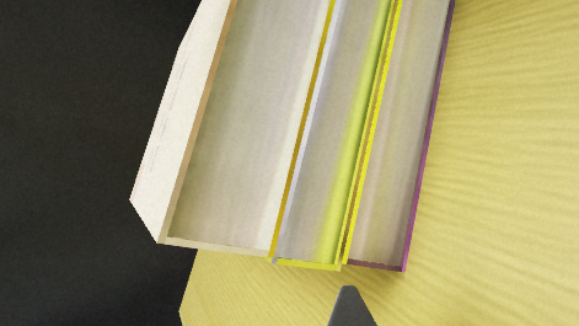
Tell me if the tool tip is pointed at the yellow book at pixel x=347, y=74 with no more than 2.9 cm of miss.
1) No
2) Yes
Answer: 1)
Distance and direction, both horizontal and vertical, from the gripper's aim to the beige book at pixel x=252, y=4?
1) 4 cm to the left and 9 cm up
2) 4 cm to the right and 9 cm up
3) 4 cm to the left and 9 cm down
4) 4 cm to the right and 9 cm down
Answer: 1)
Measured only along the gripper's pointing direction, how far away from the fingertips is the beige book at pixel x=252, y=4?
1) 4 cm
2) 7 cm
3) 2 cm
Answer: 2)
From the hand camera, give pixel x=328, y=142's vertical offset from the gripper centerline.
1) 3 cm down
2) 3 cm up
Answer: 2)
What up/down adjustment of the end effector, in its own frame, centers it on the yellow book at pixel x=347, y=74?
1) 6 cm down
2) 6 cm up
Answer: 2)
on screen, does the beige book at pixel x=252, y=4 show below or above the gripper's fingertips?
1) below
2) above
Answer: 2)
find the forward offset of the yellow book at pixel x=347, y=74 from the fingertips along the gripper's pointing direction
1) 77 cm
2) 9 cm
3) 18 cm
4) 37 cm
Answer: 2)
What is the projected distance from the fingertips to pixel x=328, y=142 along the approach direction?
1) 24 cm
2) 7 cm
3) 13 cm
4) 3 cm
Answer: 2)
